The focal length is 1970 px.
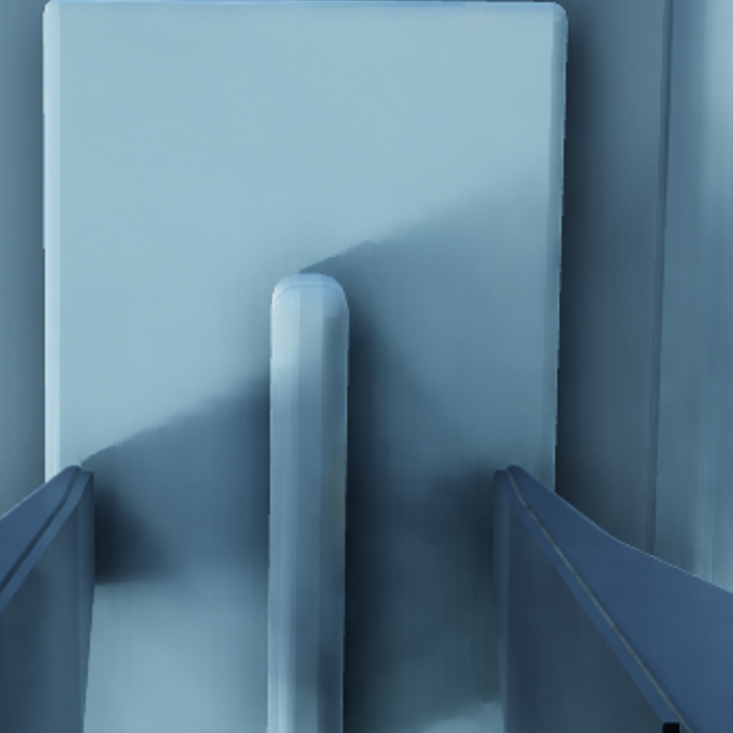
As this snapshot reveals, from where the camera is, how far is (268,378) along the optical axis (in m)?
0.19

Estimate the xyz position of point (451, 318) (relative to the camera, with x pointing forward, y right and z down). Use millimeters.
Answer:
(189, 8, -5)

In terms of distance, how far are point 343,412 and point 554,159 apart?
0.03m

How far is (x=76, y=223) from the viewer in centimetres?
18.6

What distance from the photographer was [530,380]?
0.19 meters

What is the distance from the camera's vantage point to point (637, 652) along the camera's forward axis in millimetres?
135

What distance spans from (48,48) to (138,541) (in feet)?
0.16

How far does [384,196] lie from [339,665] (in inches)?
1.74

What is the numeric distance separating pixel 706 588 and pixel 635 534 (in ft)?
0.16

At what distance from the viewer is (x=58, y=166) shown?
18.5 centimetres

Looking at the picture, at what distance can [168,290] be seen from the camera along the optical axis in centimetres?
18.8

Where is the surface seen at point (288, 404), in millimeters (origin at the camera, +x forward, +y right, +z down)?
(179, -7, 3)

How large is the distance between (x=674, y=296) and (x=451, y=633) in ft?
0.13

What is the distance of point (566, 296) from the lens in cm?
19.4

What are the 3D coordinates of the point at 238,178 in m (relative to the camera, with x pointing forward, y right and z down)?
(0.186, -0.012, -0.018)

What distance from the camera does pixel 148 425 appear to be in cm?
19.0

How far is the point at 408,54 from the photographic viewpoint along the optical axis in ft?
0.61
